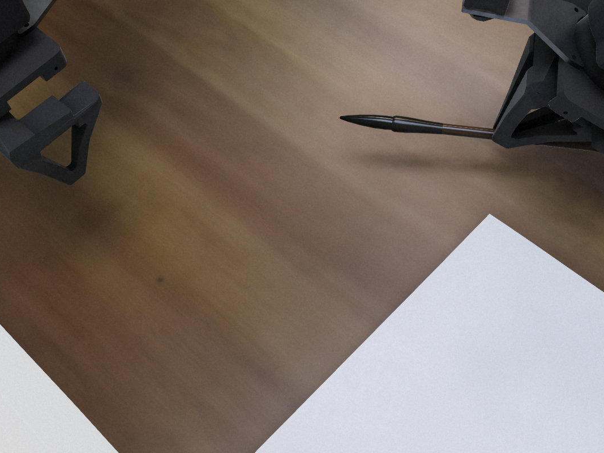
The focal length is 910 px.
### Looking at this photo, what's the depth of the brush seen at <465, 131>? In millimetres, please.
633 millimetres.

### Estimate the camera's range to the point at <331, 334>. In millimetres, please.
625 millimetres.

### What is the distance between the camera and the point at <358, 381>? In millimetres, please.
603 millimetres.

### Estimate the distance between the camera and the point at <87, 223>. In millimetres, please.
697 millimetres.

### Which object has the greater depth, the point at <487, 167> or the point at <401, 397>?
The point at <487, 167>.

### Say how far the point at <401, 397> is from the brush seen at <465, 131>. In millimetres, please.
188 millimetres.

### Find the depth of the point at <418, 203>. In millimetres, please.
673 millimetres.

